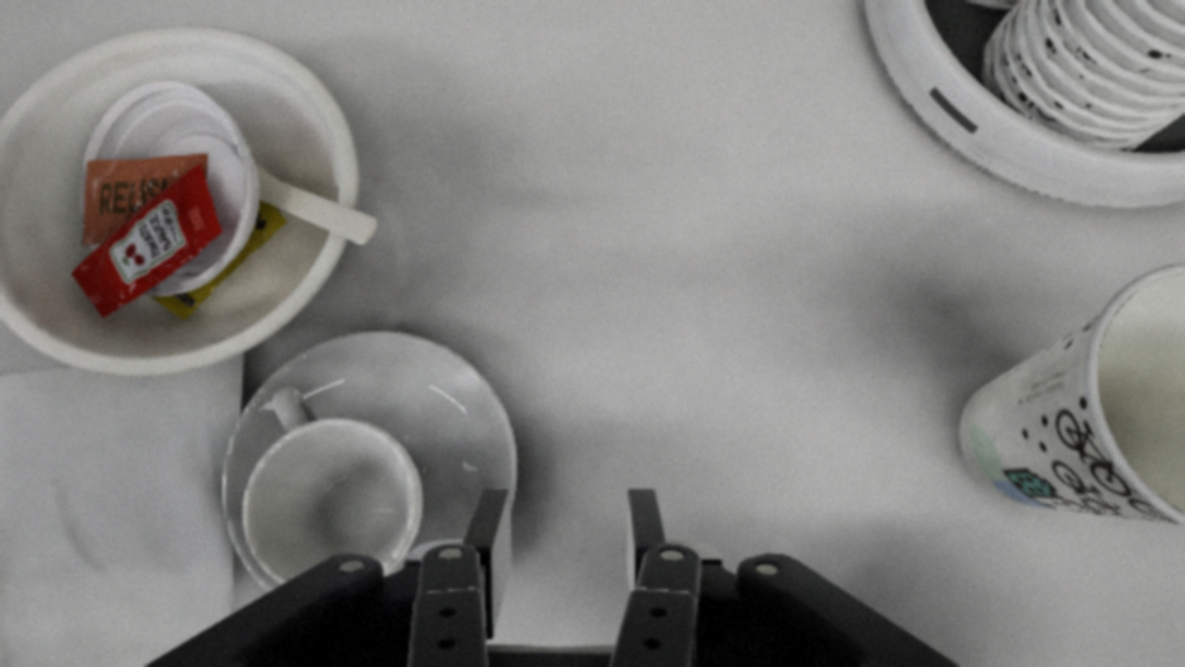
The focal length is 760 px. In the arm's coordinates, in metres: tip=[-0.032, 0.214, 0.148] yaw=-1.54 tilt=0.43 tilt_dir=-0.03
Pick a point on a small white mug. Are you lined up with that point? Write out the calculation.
Small white mug: pixel (374, 477)
Spot straight below the gripper: (569, 527)
Error right in the image ≈ -0.082 m
Error up in the image ≈ 0.021 m
Image right, in the arm's axes = (cos(yaw), sin(yaw)) = (cos(-1.54), sin(-1.54)) = (0.031, -1.000)
Image up, in the arm's axes = (-sin(yaw), cos(yaw)) = (1.000, 0.031)
Move = error right × image right + error up × image up = -0.082 × (0.031, -1.000) + 0.021 × (1.000, 0.031) = (0.018, 0.083) m
Target = tip + move = (-0.032, 0.214) + (0.018, 0.083) = (-0.014, 0.297) m
Length of the move = √(0.018² + 0.083²) = 0.085 m
Lined up (within 0.02 m)? 0.085 ≥ 0.02, so no
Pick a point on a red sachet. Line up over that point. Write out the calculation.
Red sachet: pixel (169, 213)
Spot straight below the gripper: (569, 527)
Error right in the image ≈ -0.172 m
Error up in the image ≈ 0.129 m
Image right, in the arm's axes = (cos(yaw), sin(yaw)) = (cos(-1.54), sin(-1.54)) = (0.031, -1.000)
Image up, in the arm's axes = (-sin(yaw), cos(yaw)) = (1.000, 0.031)
Move = error right × image right + error up × image up = -0.172 × (0.031, -1.000) + 0.129 × (1.000, 0.031) = (0.124, 0.176) m
Target = tip + move = (-0.032, 0.214) + (0.124, 0.176) = (0.092, 0.390) m
Length of the move = √(0.124² + 0.176²) = 0.215 m
Lined up already (within 0.02 m)? 0.215 ≥ 0.02, so no
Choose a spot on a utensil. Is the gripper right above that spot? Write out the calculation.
Utensil: pixel (361, 234)
Spot straight below the gripper: (569, 527)
Error right in the image ≈ -0.079 m
Error up in the image ≈ 0.106 m
Image right, in the arm's axes = (cos(yaw), sin(yaw)) = (cos(-1.54), sin(-1.54)) = (0.031, -1.000)
Image up, in the arm's axes = (-sin(yaw), cos(yaw)) = (1.000, 0.031)
Move = error right × image right + error up × image up = -0.079 × (0.031, -1.000) + 0.106 × (1.000, 0.031) = (0.104, 0.082) m
Target = tip + move = (-0.032, 0.214) + (0.104, 0.082) = (0.072, 0.296) m
Length of the move = √(0.104² + 0.082²) = 0.132 m
Lined up (within 0.02 m)? 0.132 ≥ 0.02, so no
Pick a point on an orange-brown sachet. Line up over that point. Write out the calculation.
Orange-brown sachet: pixel (110, 202)
Spot straight below the gripper: (569, 527)
Error right in the image ≈ -0.202 m
Error up in the image ≈ 0.137 m
Image right, in the arm's axes = (cos(yaw), sin(yaw)) = (cos(-1.54), sin(-1.54)) = (0.031, -1.000)
Image up, in the arm's axes = (-sin(yaw), cos(yaw)) = (1.000, 0.031)
Move = error right × image right + error up × image up = -0.202 × (0.031, -1.000) + 0.137 × (1.000, 0.031) = (0.131, 0.206) m
Target = tip + move = (-0.032, 0.214) + (0.131, 0.206) = (0.099, 0.420) m
Length of the move = √(0.131² + 0.206²) = 0.244 m
Lined up already (within 0.02 m)? 0.244 ≥ 0.02, so no
